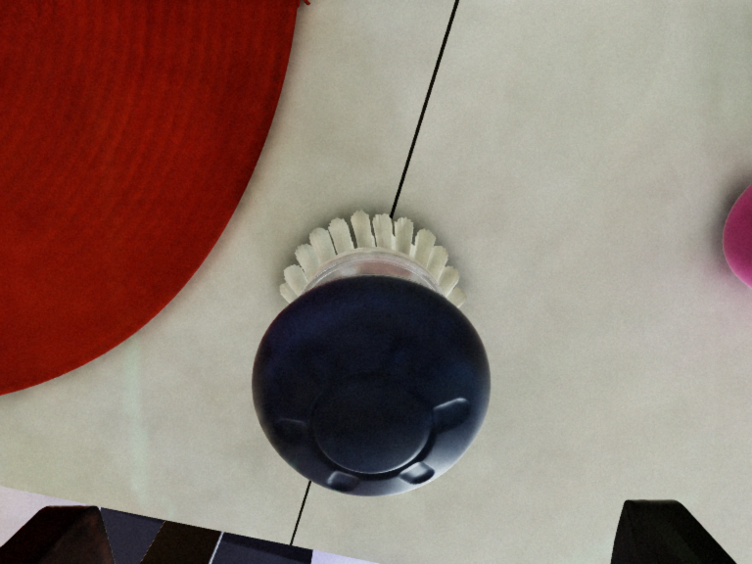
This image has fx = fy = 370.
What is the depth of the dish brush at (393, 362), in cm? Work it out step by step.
Actual span: about 5.2 cm
Opposite edges: (272, 321), (490, 395)
Span in the image = sqrt((490 - 272)^2 + (395 - 321)^2) = 230 px
Depth = focal length * actual span / span in the image = 370 * 5.2 / 230 = 8.4 cm
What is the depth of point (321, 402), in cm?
7.7
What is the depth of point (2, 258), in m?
0.147
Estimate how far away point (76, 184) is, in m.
0.139
